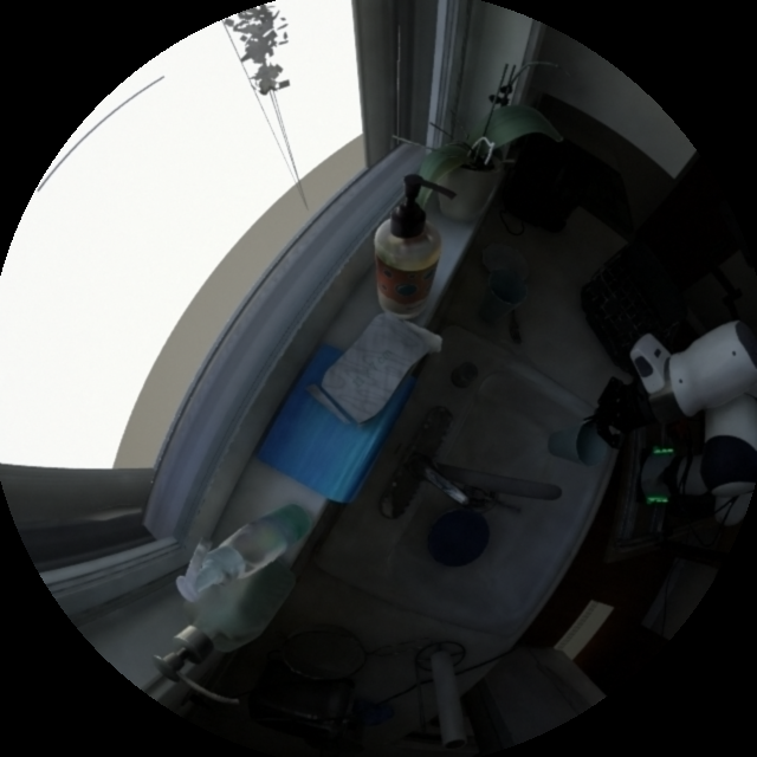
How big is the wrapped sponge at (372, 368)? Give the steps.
True size ≈ 11.9 cm
Edge pixels: (339, 404), (415, 325)
Size in the image = √((415 − 339)² + (404 − 325)²) = 110 px
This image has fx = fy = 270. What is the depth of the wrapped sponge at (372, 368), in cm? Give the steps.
Depth = focal length × true size ÷ size in the image = 270 × 11.9 ÷ 110 = 29.2 cm
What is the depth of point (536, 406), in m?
0.611
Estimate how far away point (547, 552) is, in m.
0.483
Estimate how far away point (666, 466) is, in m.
0.422
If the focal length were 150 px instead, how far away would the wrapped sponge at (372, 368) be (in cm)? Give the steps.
Depth = focal length × true size ÷ size in the image = 150 × 11.9 ÷ 110 = 16.2 cm
